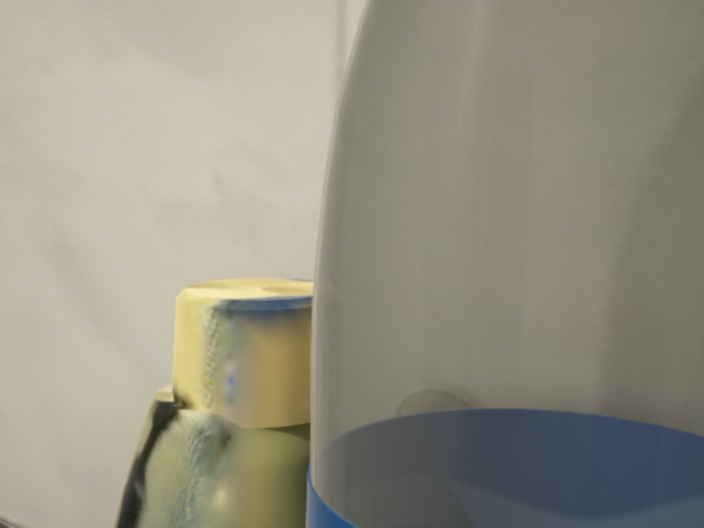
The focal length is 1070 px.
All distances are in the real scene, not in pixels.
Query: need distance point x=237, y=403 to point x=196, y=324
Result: 2.1 cm.
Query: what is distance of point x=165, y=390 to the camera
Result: 27.1 cm.
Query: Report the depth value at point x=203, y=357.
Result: 24.8 cm.
